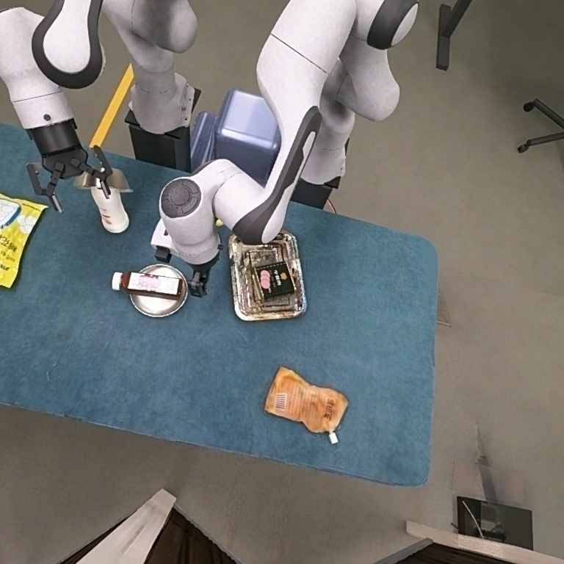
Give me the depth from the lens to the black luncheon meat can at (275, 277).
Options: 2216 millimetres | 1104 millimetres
1104 millimetres
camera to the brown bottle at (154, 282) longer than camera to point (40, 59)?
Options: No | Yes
Yes
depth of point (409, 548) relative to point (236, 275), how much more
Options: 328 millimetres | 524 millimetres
328 millimetres
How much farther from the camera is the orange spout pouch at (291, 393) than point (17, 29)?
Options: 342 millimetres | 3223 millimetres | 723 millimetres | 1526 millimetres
342 millimetres
